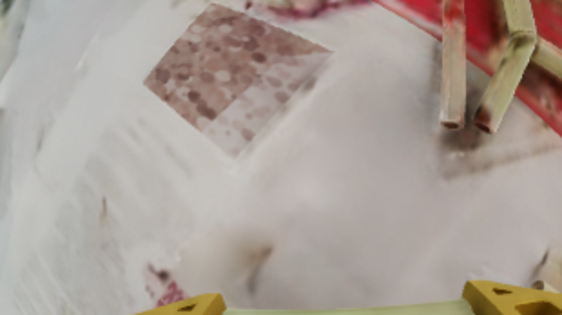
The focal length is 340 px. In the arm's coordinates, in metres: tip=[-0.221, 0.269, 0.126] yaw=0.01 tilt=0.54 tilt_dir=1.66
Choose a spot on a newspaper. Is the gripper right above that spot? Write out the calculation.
Newspaper: at (15, 22)
Where the gripper would land: (346, 265)
Gap right in the picture ≈ -0.274 m
Gap up in the picture ≈ 0.196 m
Picture right, in the arm's axes = (cos(yaw), sin(yaw)) = (cos(0.01), sin(0.01)) = (1.000, 0.010)
Picture up, in the arm's axes = (-sin(yaw), cos(yaw)) = (-0.010, 1.000)
Move = gap right * picture right + gap up * picture up = -0.274 * (1.000, 0.010) + 0.196 * (-0.010, 1.000) = (-0.276, 0.193) m
New position = tip + move = (-0.221, 0.269) + (-0.276, 0.193) = (-0.497, 0.462) m
Distance to move = sqrt((-0.276)^2 + 0.193^2) = 0.337 m
Lined up (within 0.02 m)? 0.337 >= 0.02, so no
